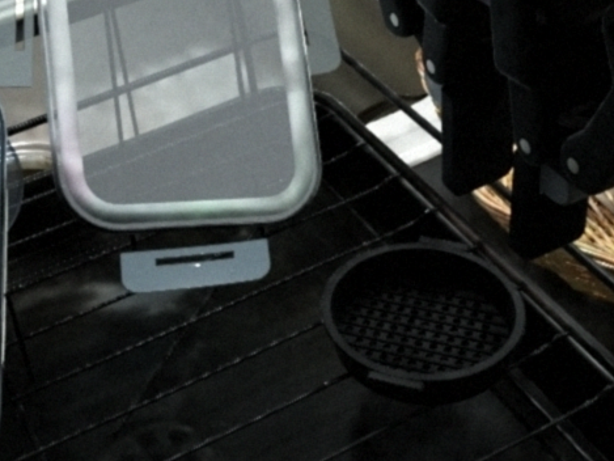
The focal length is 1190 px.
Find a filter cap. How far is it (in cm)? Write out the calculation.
Location: (498, 307)
Edge pixels: (335, 347), (522, 297)
Apparent size = √((522 - 335)² + (347 - 297)²) = 194 px
Real size ≈ 6.9 cm
Depth = focal length × real size / apparent size = 1190 × 6.9 / 194 = 42.3 cm
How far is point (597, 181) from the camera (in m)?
0.276
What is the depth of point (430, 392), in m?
0.399
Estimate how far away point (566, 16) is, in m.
0.275
